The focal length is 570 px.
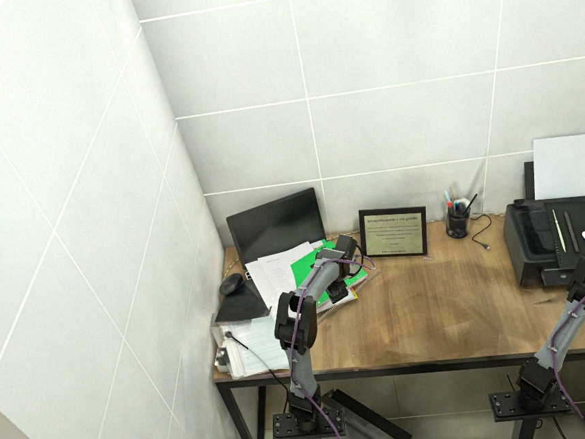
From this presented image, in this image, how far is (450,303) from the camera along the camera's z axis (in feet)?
6.153

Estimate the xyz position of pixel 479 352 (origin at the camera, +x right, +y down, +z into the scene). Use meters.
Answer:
(0.569, 0.404, 1.728)

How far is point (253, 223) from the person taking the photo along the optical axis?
2042 mm

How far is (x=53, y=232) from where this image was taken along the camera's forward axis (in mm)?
1005

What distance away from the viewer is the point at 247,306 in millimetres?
1921

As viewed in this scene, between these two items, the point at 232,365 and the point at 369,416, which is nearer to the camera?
the point at 232,365

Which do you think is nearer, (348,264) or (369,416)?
(348,264)

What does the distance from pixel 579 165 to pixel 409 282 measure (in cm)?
69.1

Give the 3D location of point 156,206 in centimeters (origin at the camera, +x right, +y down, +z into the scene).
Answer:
(-37.6, -3.7, 154.9)

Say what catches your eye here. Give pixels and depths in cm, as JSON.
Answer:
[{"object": "black pen holder", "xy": [460, 231], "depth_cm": 204.8}, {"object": "black printer", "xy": [523, 248], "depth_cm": 181.9}, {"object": "black framed plaque", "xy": [375, 241], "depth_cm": 205.1}, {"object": "open black laptop", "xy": [268, 231], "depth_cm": 207.3}, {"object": "printed document", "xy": [239, 352], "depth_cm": 181.3}]

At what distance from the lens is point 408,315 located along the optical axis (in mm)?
1868

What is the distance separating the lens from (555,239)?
181.5cm

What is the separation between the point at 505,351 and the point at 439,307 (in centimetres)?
24.6

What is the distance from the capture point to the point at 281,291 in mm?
1952

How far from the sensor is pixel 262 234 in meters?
2.070

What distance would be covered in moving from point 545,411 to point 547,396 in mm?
84

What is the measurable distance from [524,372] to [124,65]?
1324mm

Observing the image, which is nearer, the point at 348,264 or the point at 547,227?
the point at 348,264
